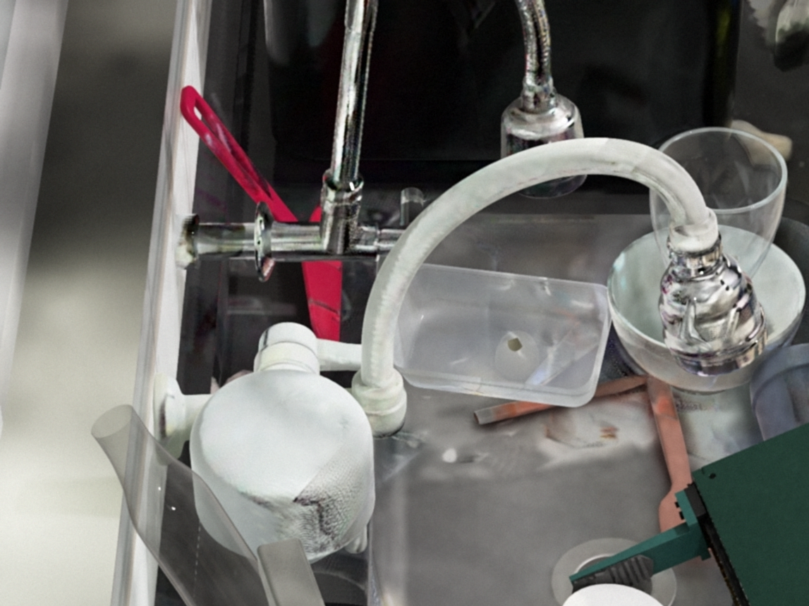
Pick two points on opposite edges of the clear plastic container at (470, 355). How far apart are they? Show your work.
Actual size ~ 9.0 cm
Edge pixels: (494, 396), (510, 273)
Size in pixels = sqrt((510 - 494)**2 + (396 - 273)**2) = 124 px
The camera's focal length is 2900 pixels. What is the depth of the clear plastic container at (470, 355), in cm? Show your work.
Distance = focal length * actual size / size in pixels = 2900 * 9.0 / 124 = 210.5 cm
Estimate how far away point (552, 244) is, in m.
2.137
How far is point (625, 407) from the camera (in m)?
2.100
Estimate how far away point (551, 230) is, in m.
2.128
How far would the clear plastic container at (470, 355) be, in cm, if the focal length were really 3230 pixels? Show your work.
Distance = focal length * actual size / size in pixels = 3230 * 9.0 / 124 = 234.4 cm
